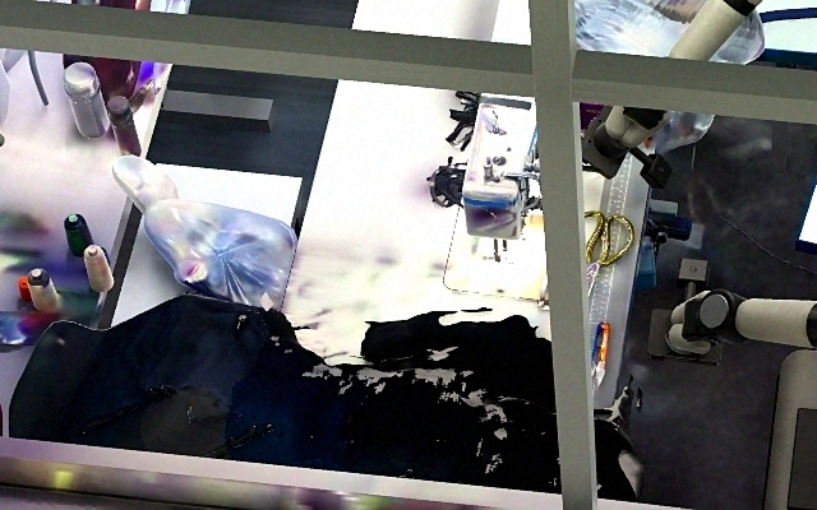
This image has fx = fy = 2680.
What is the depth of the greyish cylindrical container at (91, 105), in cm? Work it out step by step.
Physical span: about 5.1 cm
Opposite edges: (71, 105), (102, 95)
Span in pixels = sqrt((102 - 71)^2 + (105 - 95)^2) = 33 px
Depth = focal length * physical span / span in pixels = 2680 * 5.1 / 33 = 414.2 cm
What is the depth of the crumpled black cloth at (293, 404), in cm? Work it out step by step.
Physical span: about 17.9 cm
Opposite edges: (233, 386), (349, 421)
Span in pixels = sqrt((349 - 233)^2 + (421 - 386)^2) = 121 px
Depth = focal length * physical span / span in pixels = 2680 * 17.9 / 121 = 396.5 cm
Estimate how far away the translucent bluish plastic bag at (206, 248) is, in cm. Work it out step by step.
Physical span: about 23.2 cm
Opposite edges: (146, 235), (290, 267)
Span in pixels = sqrt((290 - 146)^2 + (267 - 235)^2) = 148 px
Depth = focal length * physical span / span in pixels = 2680 * 23.2 / 148 = 420.1 cm
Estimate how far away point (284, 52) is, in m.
2.789
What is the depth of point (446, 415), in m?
3.940
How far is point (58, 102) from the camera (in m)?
4.436
